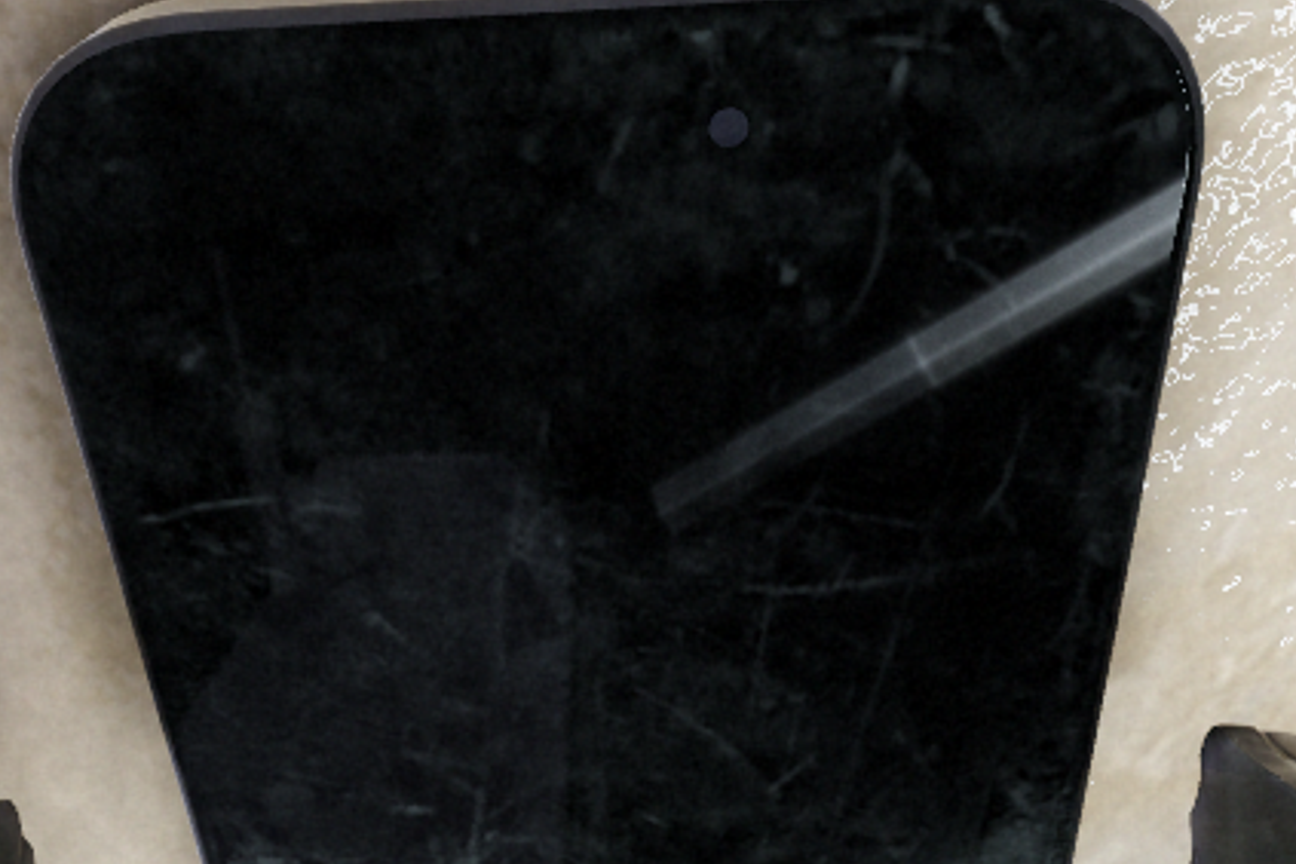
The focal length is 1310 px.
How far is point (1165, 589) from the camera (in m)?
0.107
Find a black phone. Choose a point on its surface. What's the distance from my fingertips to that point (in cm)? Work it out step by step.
Where the fingertips would meet: pixel (613, 834), depth ≈ 9.9 cm
Black phone: pixel (516, 697), depth ≈ 9.7 cm
Forward = object depth - fingertip depth = 9.7 - 9.9 = -0.2 cm
Right of the fingertips ≈ -0.7 cm
Down from the fingertips ≈ -1.1 cm
Distance = √(forward² + right² + down²) = √((-0.2)² + (-0.7)² + (-1.1)²) = 1.3 cm
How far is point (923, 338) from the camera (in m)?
0.082
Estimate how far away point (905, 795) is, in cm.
10.2
